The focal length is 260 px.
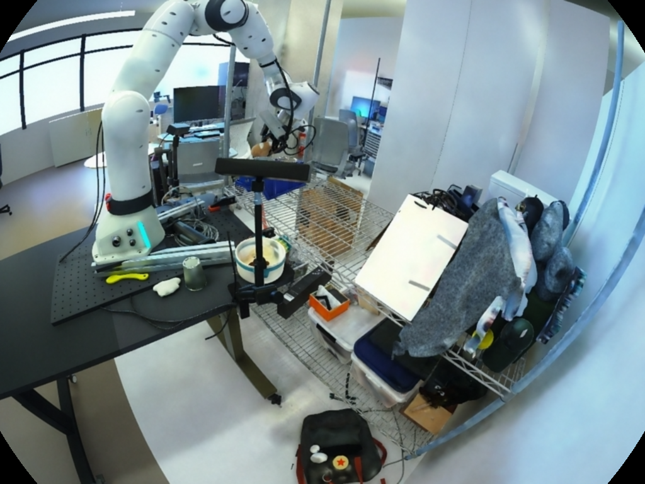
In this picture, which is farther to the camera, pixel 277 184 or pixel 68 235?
pixel 277 184

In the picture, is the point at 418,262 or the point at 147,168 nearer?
the point at 147,168

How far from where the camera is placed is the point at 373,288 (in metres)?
0.683

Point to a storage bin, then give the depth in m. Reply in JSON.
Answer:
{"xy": [370, 365], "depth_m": 0.904}

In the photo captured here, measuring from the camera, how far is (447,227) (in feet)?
2.075

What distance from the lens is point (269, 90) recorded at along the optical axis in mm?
763

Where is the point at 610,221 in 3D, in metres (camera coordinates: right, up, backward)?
(0.830, 0.059, -0.404)

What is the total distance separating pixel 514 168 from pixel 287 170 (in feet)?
4.498

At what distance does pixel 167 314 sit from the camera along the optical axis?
476 millimetres

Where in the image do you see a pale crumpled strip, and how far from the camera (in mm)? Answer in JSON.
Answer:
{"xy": [528, 271], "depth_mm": 428}

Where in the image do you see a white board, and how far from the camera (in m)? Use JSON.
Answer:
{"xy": [407, 249], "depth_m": 0.669}

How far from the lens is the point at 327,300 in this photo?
3.736 ft

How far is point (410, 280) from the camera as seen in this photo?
642 mm

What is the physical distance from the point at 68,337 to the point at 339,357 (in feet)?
3.406

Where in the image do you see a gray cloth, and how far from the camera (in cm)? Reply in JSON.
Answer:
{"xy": [485, 237], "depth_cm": 53.4}

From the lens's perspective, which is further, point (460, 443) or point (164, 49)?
point (460, 443)

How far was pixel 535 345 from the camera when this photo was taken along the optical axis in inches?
23.94

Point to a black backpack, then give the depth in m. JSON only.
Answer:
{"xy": [355, 453], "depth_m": 0.751}

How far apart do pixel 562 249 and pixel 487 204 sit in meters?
0.228

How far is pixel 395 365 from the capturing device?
3.031ft

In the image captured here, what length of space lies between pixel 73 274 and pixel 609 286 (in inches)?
47.90

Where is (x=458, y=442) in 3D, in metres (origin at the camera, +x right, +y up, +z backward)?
(0.485, -0.717, -0.632)
